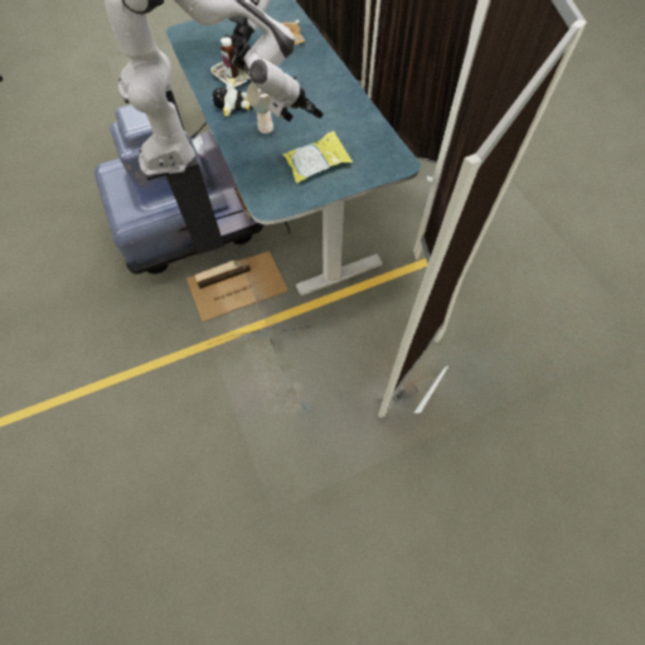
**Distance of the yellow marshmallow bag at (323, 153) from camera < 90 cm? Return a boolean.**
false

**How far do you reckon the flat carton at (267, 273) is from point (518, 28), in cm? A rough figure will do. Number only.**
158

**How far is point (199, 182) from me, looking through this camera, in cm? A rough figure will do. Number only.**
195

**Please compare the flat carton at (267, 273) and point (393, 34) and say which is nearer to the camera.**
point (393, 34)

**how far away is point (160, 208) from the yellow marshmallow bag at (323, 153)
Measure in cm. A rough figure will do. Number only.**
89

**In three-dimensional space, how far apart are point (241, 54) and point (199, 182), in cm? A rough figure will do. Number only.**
61

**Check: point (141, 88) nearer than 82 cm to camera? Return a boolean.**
false

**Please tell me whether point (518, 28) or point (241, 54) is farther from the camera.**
point (241, 54)

